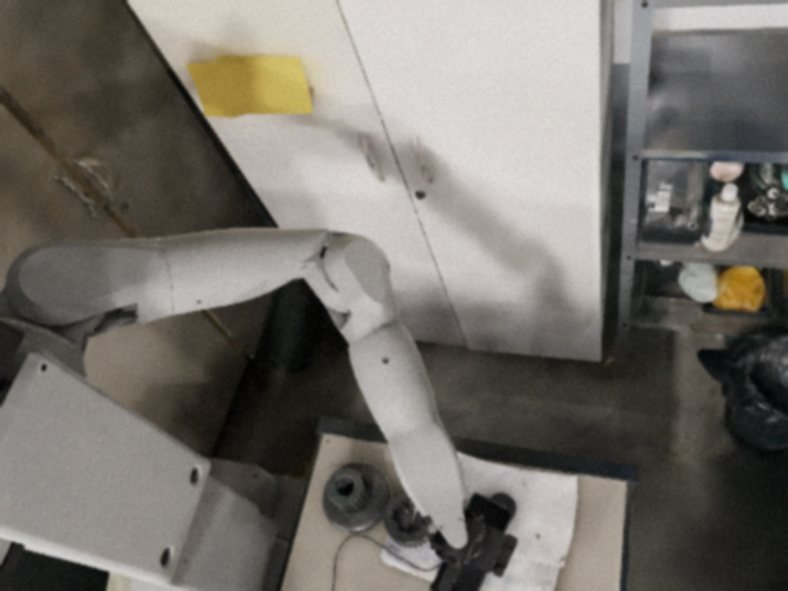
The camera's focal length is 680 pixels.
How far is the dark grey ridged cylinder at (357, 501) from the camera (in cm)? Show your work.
True size ≈ 13.2 cm
Endpoints: (357, 461), (357, 534)
Size in the image = 534 - 461 = 73 px
Depth = focal length * true size / size in the image = 680 * 13.2 / 73 = 123.0 cm
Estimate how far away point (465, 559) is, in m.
0.956
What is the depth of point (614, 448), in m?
1.958
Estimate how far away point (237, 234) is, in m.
1.002
